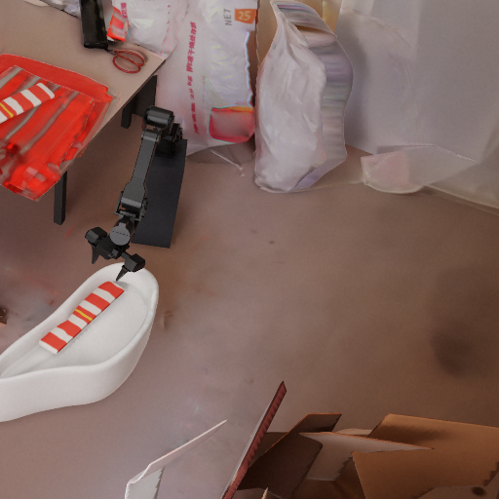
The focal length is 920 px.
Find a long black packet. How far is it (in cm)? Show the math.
Position in the image: (87, 7)
Edges: (82, 25), (105, 23)
Size in pixels = sqrt((105 - 82)^2 + (25 - 23)^2) = 23 px
True size ≈ 8.5 cm
Depth = focal length * true size / size in pixels = 920 * 8.5 / 23 = 340.0 cm
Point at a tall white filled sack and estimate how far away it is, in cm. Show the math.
Position in the image: (287, 111)
Edges: (296, 190), (310, 6)
Size in pixels = sqrt((310 - 296)^2 + (190 - 6)^2) = 185 px
True size ≈ 69.7 cm
Depth = focal length * true size / size in pixels = 920 * 69.7 / 185 = 346.6 cm
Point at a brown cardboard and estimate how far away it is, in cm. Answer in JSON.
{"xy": [291, 459], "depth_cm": 239.1}
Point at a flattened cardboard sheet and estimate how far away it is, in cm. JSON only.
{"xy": [416, 464], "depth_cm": 233.2}
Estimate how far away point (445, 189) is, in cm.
363.4
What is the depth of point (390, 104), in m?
3.56
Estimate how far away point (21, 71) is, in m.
3.03
